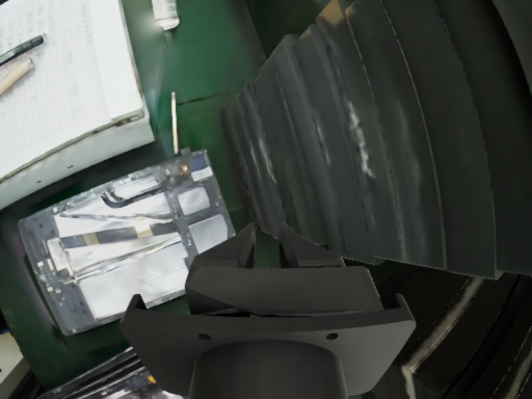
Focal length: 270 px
How far laterally do the gripper fingers have to travel to be aligned with the beige pencil located at (12, 78)? Give it in centimeters.
left by 22.5

Given the wrist camera frame, should the end effector be moved up or down to point directly at the beige pencil located at (12, 78)?
up

Figure out the distance from the fingertips to the dark marker pen located at (12, 55). Give it in centimeters. Number only.
28.4

to reach pixel (260, 145) the gripper should move how much each direction in its frame
Give it in centimeters.
left by 0.6, up by 2.9 and forward by 9.6

Pixel (117, 246): lateral and vertical shift needed to align the TCP? Give it in centimeters.
left by 16.5 and down by 6.9

Is pixel (216, 165) less than 40 cm from the gripper's fingertips? (Y/N)
Y.

